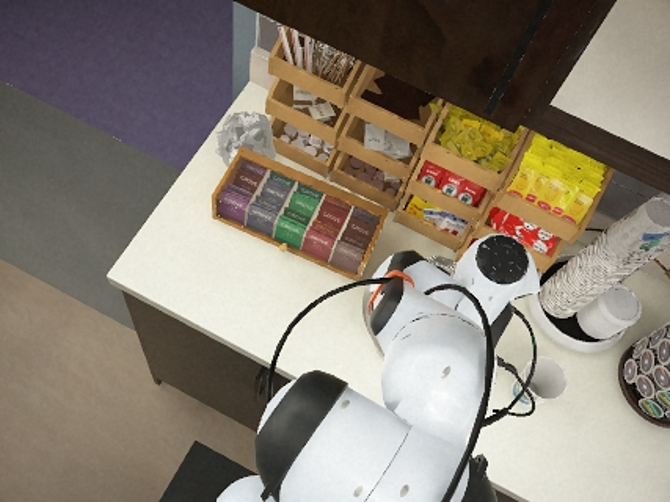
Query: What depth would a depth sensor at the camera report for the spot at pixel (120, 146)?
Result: 2.59 m.
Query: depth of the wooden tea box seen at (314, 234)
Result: 1.43 m.
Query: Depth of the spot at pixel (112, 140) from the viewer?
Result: 2.60 m.
